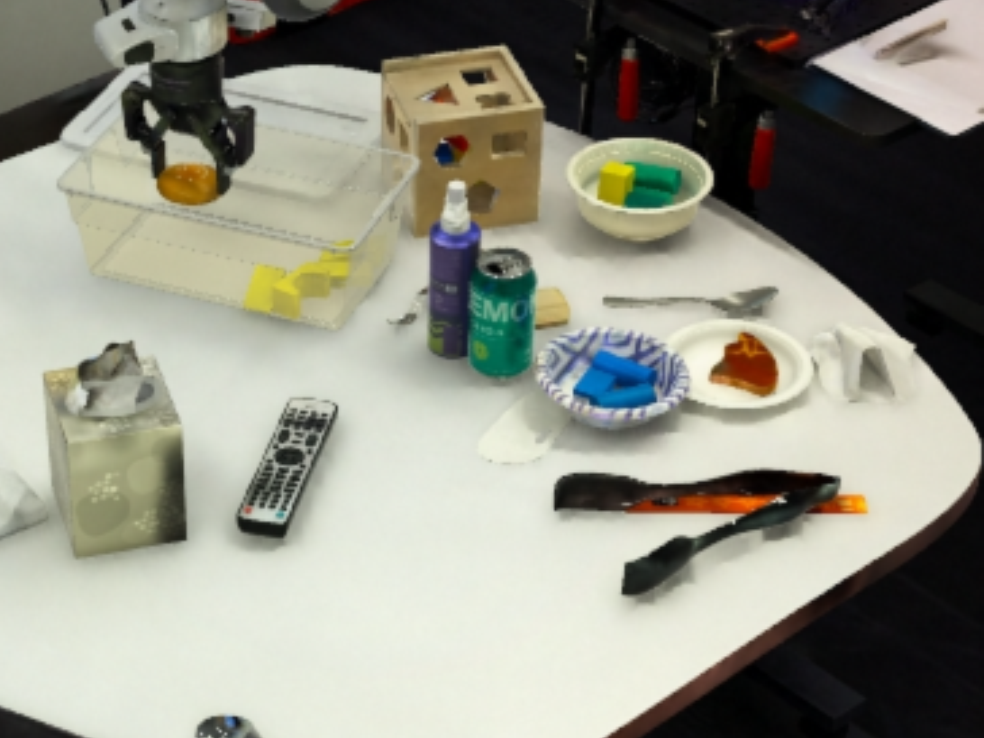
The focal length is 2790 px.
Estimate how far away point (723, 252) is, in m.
2.950
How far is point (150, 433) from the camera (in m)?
2.486
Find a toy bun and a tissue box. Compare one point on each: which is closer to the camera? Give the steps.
Toy bun: pixel (195, 193), depth ~ 289.4 cm
Tissue box: pixel (114, 466), depth ~ 249.7 cm
Comparison: 249.7 < 289.4
Answer: tissue box
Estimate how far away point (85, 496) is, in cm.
250.8
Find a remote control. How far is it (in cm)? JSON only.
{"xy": [274, 490], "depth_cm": 258.8}
